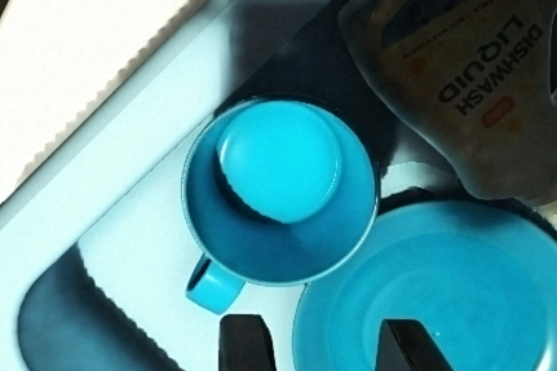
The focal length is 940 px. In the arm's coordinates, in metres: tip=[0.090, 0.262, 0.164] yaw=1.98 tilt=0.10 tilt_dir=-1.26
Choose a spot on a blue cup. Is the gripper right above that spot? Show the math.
Blue cup: pixel (279, 157)
Going straight down, the gripper lands at: (285, 176)
Offset right in the picture: about -0.003 m
Offset up in the picture: about 0.007 m
Picture right, in the arm's axes = (cos(yaw), sin(yaw)) = (cos(1.98), sin(1.98)) = (-0.398, 0.917)
Picture up, in the arm's axes = (-sin(yaw), cos(yaw)) = (-0.917, -0.398)
Move = offset right * picture right + offset up * picture up = -0.003 * (-0.398, 0.917) + 0.007 * (-0.917, -0.398) = (-0.005, -0.006) m
Target = tip + move = (0.090, 0.262) + (-0.005, -0.006) = (0.085, 0.256) m
Length of the move = sqrt((-0.005)^2 + (-0.006)^2) = 0.008 m
Lined up (within 0.02 m)? 0.008 < 0.02, so yes
